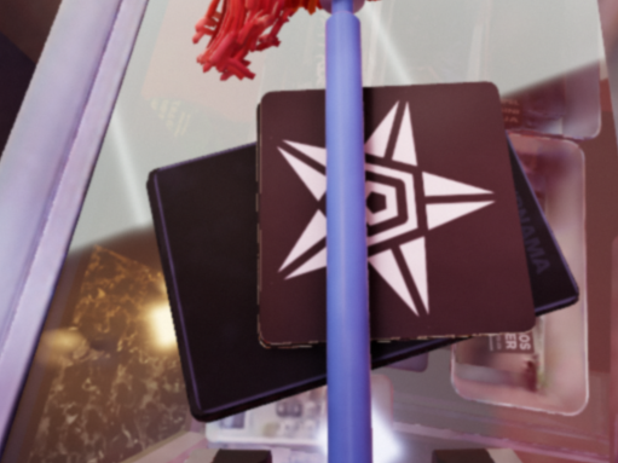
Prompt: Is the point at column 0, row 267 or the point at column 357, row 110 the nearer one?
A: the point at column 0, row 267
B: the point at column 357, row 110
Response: B

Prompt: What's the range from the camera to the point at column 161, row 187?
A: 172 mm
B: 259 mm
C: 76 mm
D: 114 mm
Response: D

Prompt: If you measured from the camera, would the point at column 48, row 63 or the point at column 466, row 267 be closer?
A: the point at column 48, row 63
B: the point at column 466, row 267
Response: B

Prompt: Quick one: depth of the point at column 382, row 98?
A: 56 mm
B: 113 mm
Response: B

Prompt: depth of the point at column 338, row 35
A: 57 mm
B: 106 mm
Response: B

